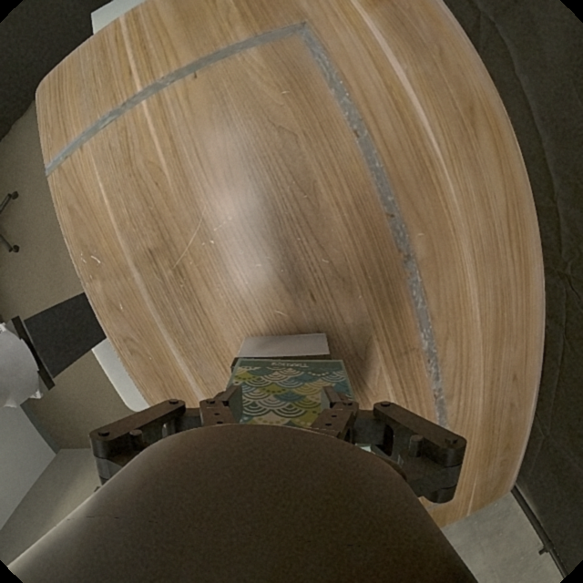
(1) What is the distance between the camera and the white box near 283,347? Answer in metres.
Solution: The white box near 283,347 sits about 0.329 metres away.
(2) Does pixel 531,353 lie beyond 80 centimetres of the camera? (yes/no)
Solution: no
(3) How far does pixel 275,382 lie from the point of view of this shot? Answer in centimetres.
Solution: Depth: 23.8 centimetres.
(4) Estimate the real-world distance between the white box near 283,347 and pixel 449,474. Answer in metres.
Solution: Around 0.269 metres.
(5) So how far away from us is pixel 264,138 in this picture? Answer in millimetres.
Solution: It's about 298 millimetres away.
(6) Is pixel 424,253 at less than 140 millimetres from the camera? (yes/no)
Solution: no
